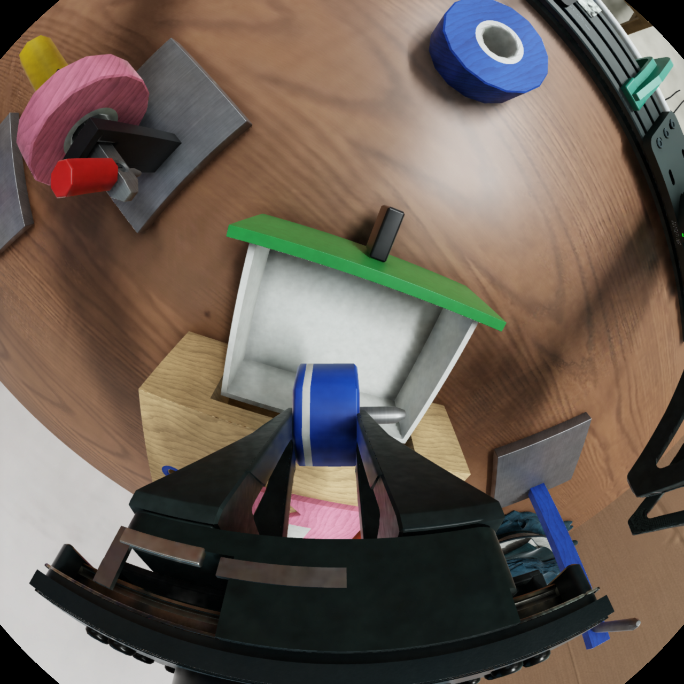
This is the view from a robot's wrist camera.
How far off is the blue roll at (493, 36) from the fingertips in each gripper direction in centimetres?
=> 10.2 to the right, 21.8 up and 7.1 forward
Tell me the gap between the fingertips and the stand at (530, 457). (in centimetres)
=> 29.3
